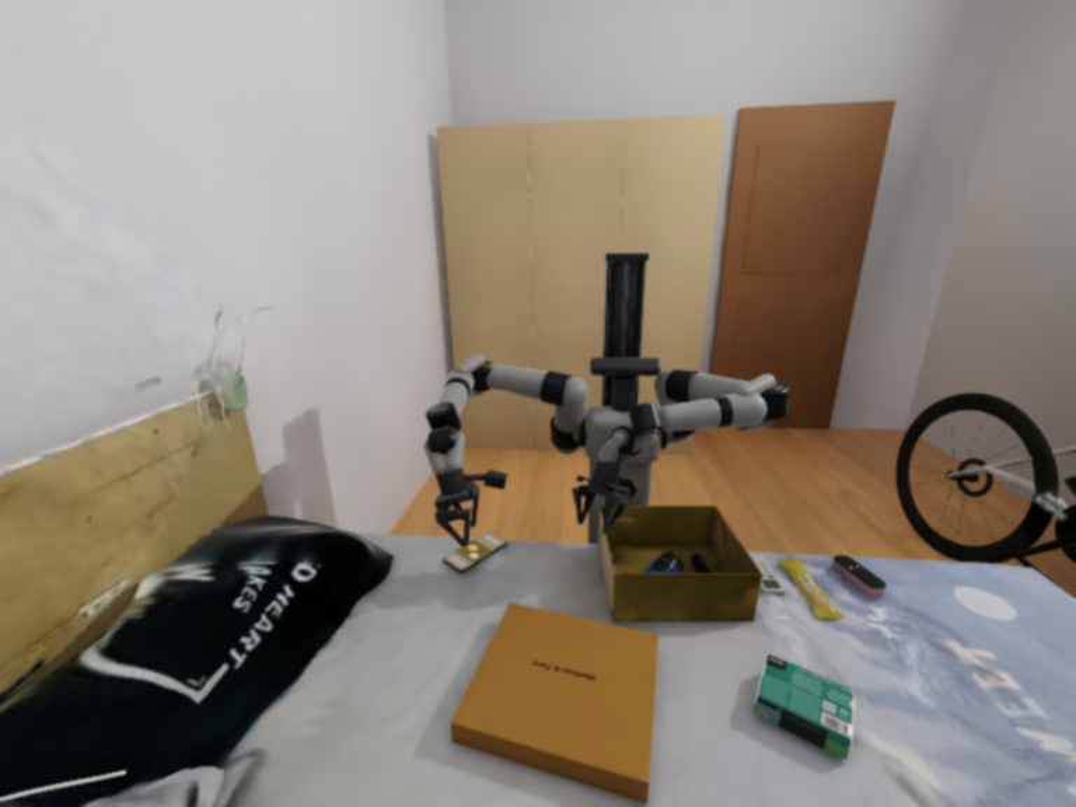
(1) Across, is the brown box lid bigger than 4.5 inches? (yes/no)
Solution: yes
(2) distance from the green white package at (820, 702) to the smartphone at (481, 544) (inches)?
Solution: 28.8
